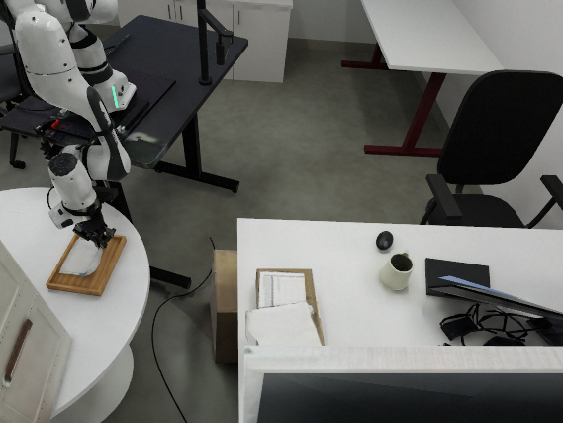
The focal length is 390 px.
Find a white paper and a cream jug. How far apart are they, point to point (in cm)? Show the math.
White paper: pixel (276, 293), depth: about 117.9 cm
Cream jug: pixel (398, 273), depth: about 126.0 cm
Offset across the image: about 39.6 cm
Depth offset = 126.0 - 117.9 = 8.1 cm
Distance = sqrt(offset across the image^2 + depth offset^2) = sqrt(39.6^2 + 8.1^2) = 40.4 cm
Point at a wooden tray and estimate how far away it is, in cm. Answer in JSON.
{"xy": [111, 266], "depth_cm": 128.1}
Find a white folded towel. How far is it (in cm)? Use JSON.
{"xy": [83, 263], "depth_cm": 129.3}
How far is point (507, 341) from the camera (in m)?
1.180
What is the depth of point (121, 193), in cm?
165.0
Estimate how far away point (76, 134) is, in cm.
136.3
